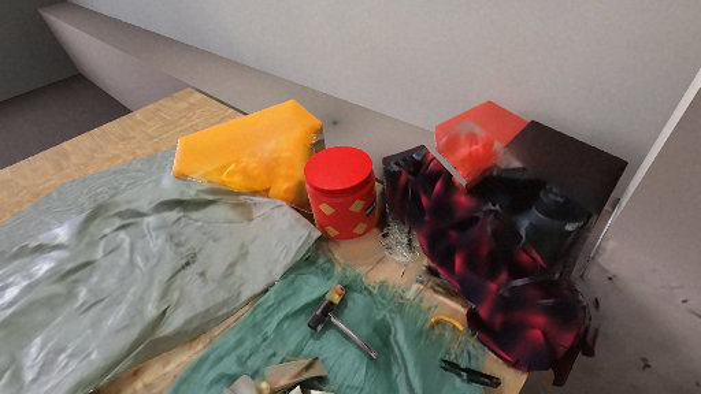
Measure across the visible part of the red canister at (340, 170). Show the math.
Physical span: about 16.0 cm
Edge pixels: (303, 170), (372, 170)
Span in the image = 372 - 303 = 69 px
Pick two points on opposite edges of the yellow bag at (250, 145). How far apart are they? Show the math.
Physical span: about 26.2 cm
Edge pixels: (242, 202), (255, 112)
Span in the image = sqrt((255 - 242)^2 + (202 - 112)^2) = 91 px
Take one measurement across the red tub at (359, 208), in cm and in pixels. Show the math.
Physical span: about 15.5 cm
Edge pixels: (313, 213), (376, 202)
Span in the image = sqrt((376 - 313)^2 + (213 - 202)^2) = 64 px
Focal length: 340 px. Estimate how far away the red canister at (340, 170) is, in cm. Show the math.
Depth = focal length * physical span / span in the image = 340 * 16.0 / 69 = 78.8 cm
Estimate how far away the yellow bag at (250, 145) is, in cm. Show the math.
Depth = focal length * physical span / span in the image = 340 * 26.2 / 91 = 97.9 cm
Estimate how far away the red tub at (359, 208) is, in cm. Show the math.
Depth = focal length * physical span / span in the image = 340 * 15.5 / 64 = 82.3 cm
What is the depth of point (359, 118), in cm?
127.6
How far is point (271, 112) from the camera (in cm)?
97.8
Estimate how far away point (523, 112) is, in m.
0.904
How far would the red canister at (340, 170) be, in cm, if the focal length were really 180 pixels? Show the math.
Depth = focal length * physical span / span in the image = 180 * 16.0 / 69 = 41.7 cm
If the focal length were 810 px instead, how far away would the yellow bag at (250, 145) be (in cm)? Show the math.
Depth = focal length * physical span / span in the image = 810 * 26.2 / 91 = 233.2 cm
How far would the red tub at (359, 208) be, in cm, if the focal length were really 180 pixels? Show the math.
Depth = focal length * physical span / span in the image = 180 * 15.5 / 64 = 43.6 cm
